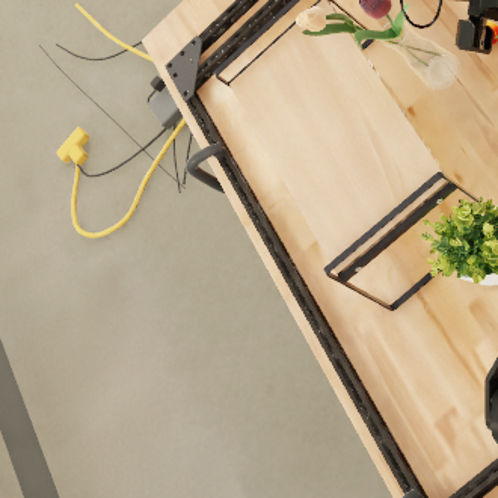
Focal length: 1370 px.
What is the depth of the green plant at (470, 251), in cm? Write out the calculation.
True span ≈ 10.6 cm
Endpoints: (463, 199), (475, 283)
Span in the image = √((475 − 463)² + (283 − 199)²) = 85 px
Distance from the camera = focal length × true span ÷ span in the image = 1370 × 10.6 ÷ 85 = 170.8 cm
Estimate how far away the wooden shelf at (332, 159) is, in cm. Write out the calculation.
True span ≈ 19.6 cm
Endpoints: (288, 188), (405, 113)
Span in the image = √((405 − 288)² + (188 − 113)²) = 139 px
Distance from the camera = focal length × true span ÷ span in the image = 1370 × 19.6 ÷ 139 = 193.2 cm
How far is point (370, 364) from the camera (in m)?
1.87
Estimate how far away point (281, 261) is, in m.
2.01
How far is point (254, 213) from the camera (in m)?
2.07
